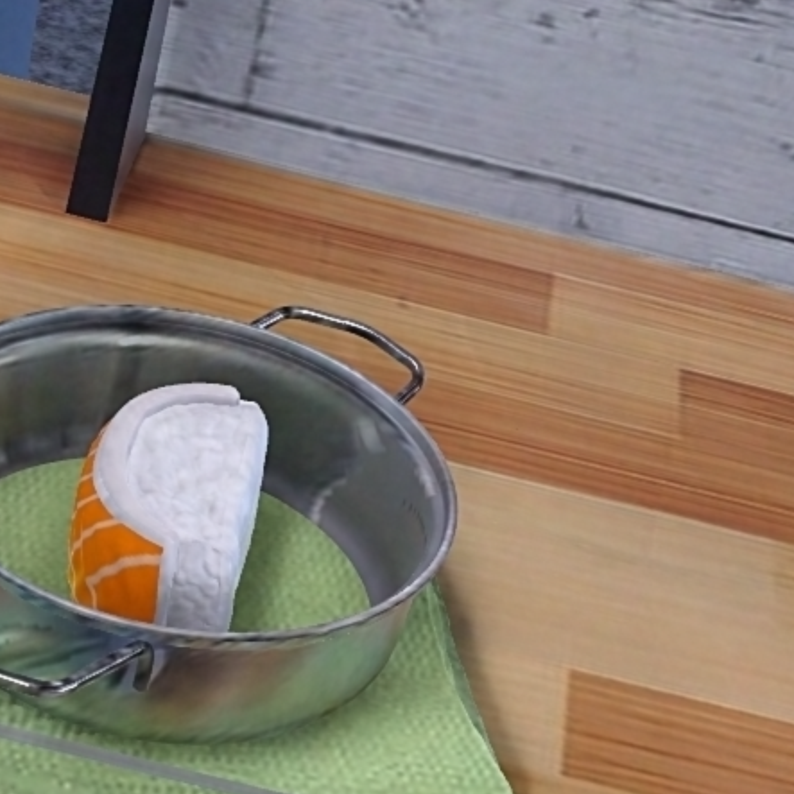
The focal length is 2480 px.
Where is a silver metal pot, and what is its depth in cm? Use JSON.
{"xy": [343, 416], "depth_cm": 46.3}
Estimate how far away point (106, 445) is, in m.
0.425
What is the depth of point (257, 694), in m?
0.402
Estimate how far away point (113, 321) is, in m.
0.466
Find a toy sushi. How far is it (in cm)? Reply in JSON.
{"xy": [167, 509], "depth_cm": 41.4}
